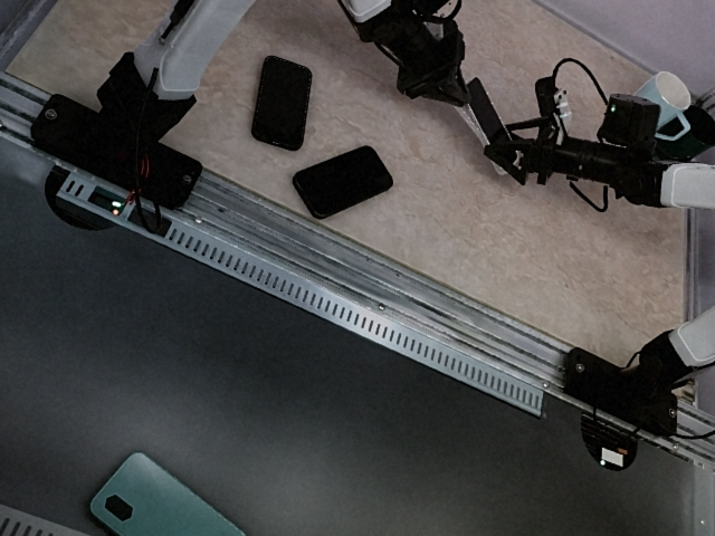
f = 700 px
From the camera's point of view, which is nearer: the light blue mug at (665,93) or the spot at (419,256)?
spot at (419,256)
From the camera's point of view, which is nearer: the spot at (92,109) or the spot at (294,42)?
spot at (92,109)
From the camera's point of view, which is nearer: the spot at (66,436) or the spot at (525,149)?
spot at (66,436)
If I'm looking through this camera, how far away is the spot at (611,146)? [cm] Number only.
100.7
Give the depth of the black phone at (479,109) relative to the camera. [cm] Number only.
106.3
